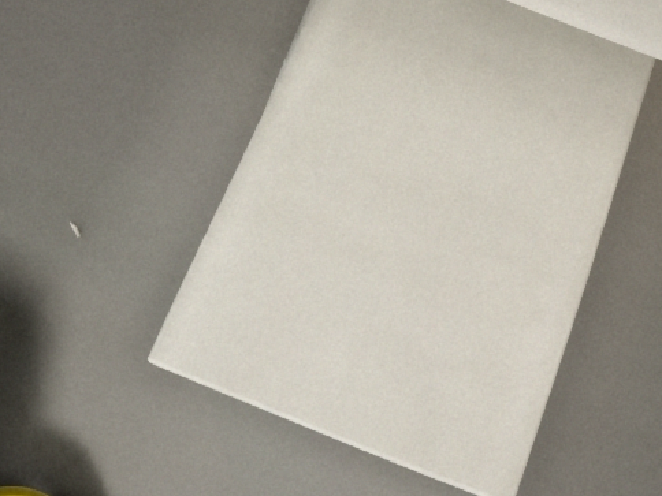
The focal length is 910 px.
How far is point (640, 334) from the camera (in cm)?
31.0
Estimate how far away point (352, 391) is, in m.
0.25
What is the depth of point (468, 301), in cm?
25.8
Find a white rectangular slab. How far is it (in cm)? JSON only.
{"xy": [400, 170], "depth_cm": 26.9}
